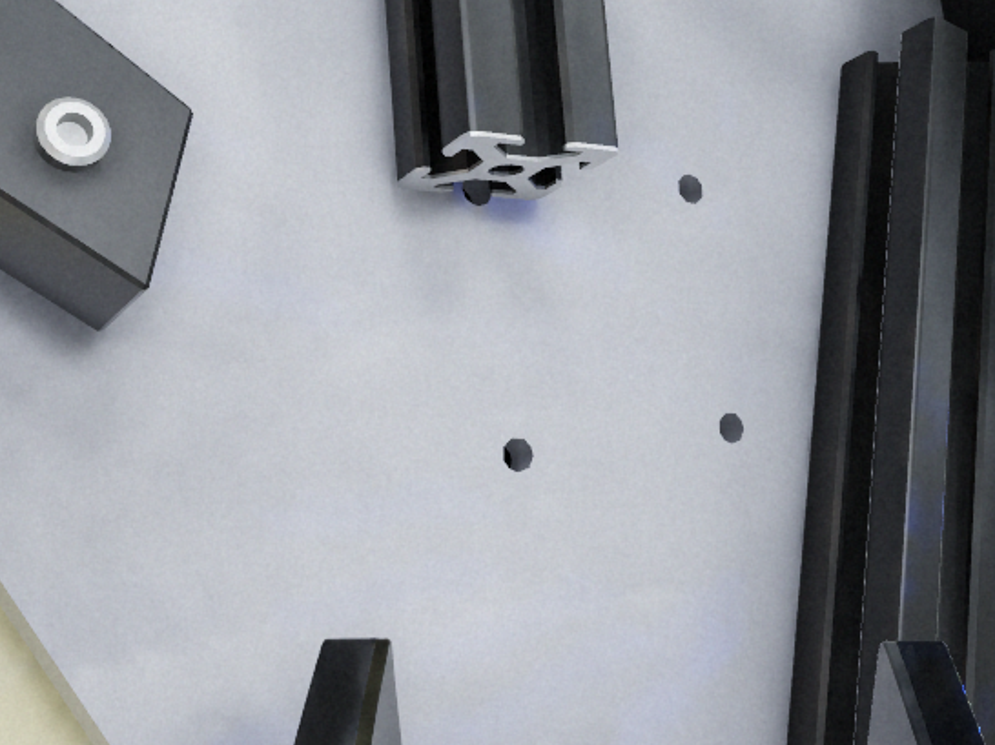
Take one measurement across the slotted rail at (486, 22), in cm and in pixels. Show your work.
Actual size ≈ 3.3 cm
Edges: (386, 29), (604, 14)
Size in pixels = √((604 − 386)² + (29 − 14)²) = 219 px
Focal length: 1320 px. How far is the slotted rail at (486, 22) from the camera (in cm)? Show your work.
Distance from the camera = focal length × actual size / size in pixels = 1320 × 3.3 / 219 = 19.9 cm
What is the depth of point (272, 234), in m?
0.187
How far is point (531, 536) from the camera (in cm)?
20.0
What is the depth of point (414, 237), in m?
0.199
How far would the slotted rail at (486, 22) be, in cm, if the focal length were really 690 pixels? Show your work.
Distance from the camera = focal length × actual size / size in pixels = 690 × 3.3 / 219 = 10.4 cm
